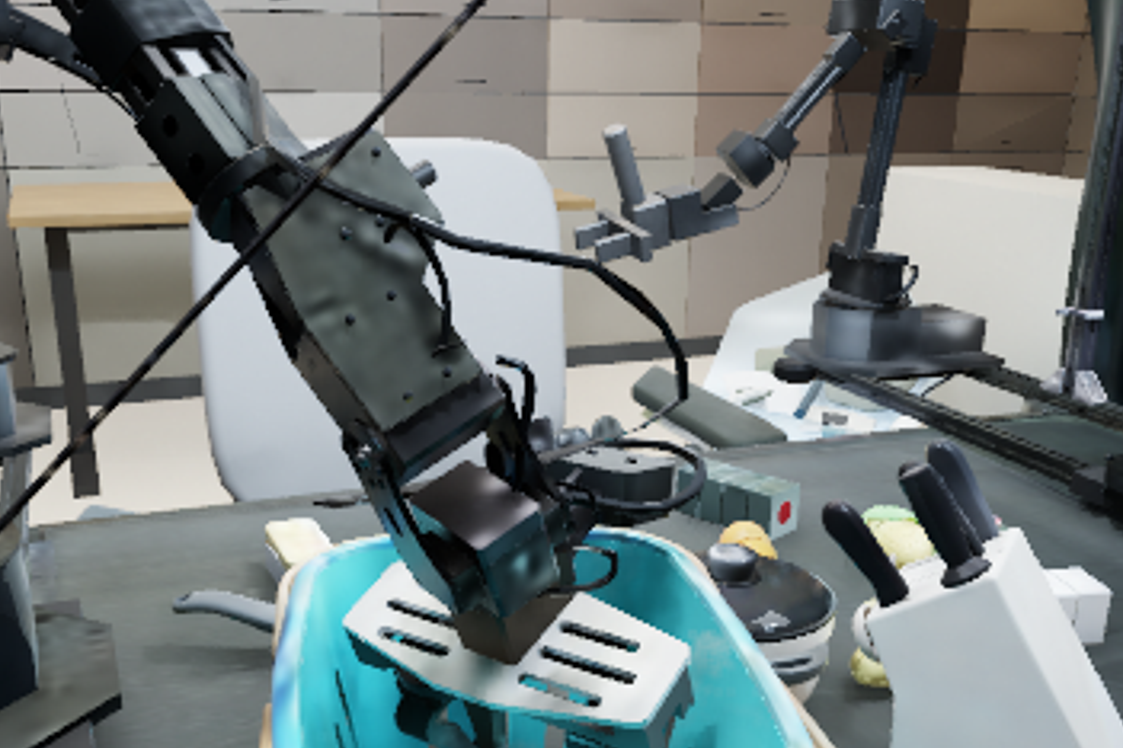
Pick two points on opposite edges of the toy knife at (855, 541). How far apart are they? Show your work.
Physical size ~ 5.6 cm
Edges: (828, 502), (900, 604)
Size in pixels = sqrt((900 - 828)**2 + (604 - 502)**2) = 125 px
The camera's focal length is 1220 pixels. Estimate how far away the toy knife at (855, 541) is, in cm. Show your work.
Distance from the camera = focal length * physical size / size in pixels = 1220 * 5.6 / 125 = 54.7 cm
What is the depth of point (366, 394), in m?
0.40
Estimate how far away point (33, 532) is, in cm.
92.4
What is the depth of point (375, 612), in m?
0.52
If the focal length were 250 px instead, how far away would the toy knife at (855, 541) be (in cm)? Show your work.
Distance from the camera = focal length * physical size / size in pixels = 250 * 5.6 / 125 = 11.2 cm
